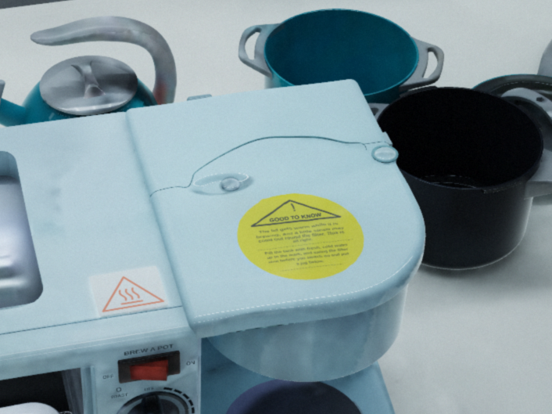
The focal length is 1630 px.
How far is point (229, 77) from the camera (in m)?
1.310
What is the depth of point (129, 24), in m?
1.148
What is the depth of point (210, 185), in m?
0.879
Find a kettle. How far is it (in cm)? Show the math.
Location: (98, 86)
Edges: (39, 85), (137, 85)
Apparent span = 137 - 39 = 98 px
True span ~ 7.1 cm
Distance from the camera = focal length * true span / apparent span = 1630 * 7.1 / 98 = 118.1 cm
